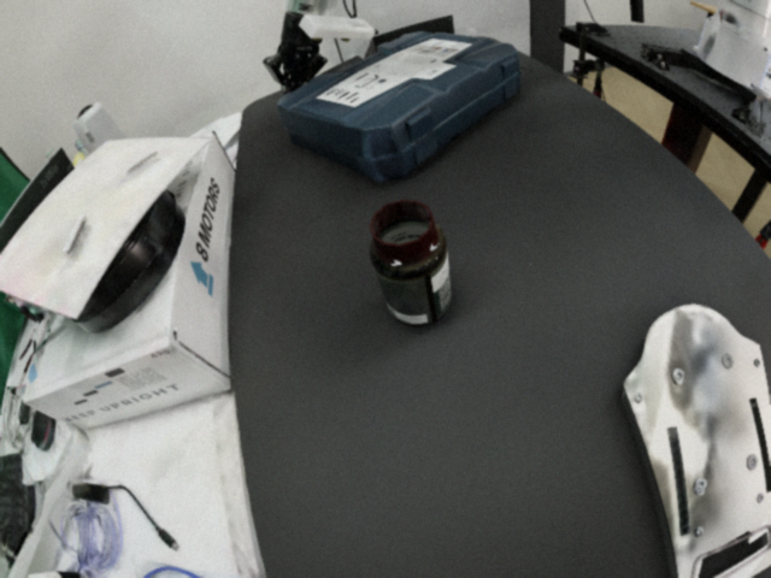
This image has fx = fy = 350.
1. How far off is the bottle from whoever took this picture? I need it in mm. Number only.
258
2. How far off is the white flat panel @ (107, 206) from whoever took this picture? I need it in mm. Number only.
300
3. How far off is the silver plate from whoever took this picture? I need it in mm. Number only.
199
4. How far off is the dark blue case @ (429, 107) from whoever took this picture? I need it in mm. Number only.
411
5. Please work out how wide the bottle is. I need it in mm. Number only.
60
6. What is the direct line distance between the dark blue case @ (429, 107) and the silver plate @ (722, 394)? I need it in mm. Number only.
463
